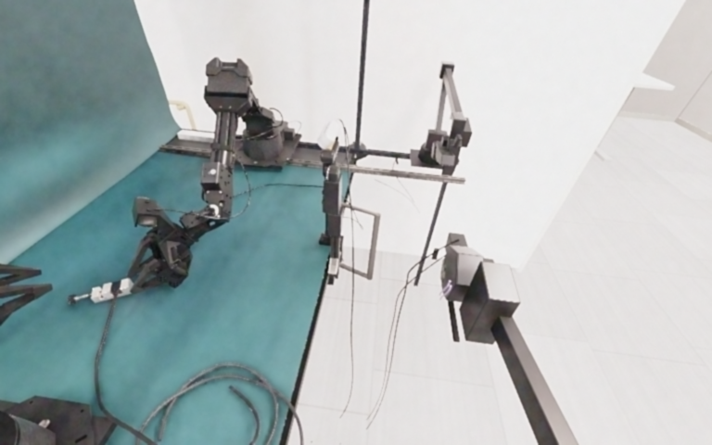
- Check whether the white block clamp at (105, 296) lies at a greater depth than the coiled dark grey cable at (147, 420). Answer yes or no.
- Yes.
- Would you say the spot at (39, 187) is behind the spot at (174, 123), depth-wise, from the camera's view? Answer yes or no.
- No.
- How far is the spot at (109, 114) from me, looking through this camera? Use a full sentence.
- The estimated depth of the spot at (109, 114) from the camera is 36.3 in.
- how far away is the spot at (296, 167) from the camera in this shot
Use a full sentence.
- The spot at (296, 167) appears at a camera distance of 42.3 in.
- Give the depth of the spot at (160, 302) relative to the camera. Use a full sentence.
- In this image, the depth of the spot at (160, 302) is roughly 24.5 in.
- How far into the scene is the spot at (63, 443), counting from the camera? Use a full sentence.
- The spot at (63, 443) has a depth from the camera of 16.1 in.
